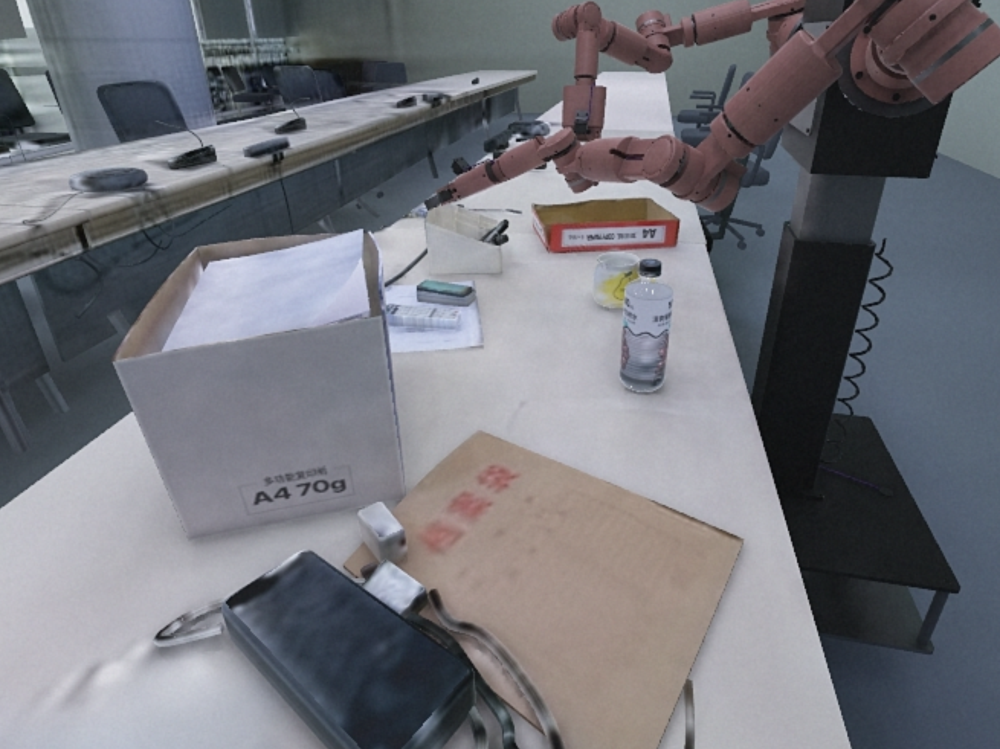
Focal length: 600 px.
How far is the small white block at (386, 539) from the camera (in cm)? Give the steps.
True span ~ 6.3 cm
Edge pixels: (363, 508), (401, 558)
Span in pixels = sqrt((401 - 363)**2 + (558 - 508)**2) = 63 px
Depth = focal length * true span / span in pixels = 600 * 6.3 / 63 = 60.0 cm
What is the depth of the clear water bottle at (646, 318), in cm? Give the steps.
True span ~ 17.0 cm
Edge pixels: (641, 391), (650, 277)
Span in pixels = sqrt((650 - 641)**2 + (391 - 277)**2) = 114 px
Depth = focal length * true span / span in pixels = 600 * 17.0 / 114 = 89.5 cm
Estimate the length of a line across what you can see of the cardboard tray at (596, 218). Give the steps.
True span ~ 36.5 cm
Edge pixels: (533, 228), (680, 221)
Span in pixels = sqrt((680 - 533)**2 + (228 - 221)**2) = 147 px
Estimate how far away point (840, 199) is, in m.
1.074
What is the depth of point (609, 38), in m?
1.287
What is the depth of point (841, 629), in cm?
122.1
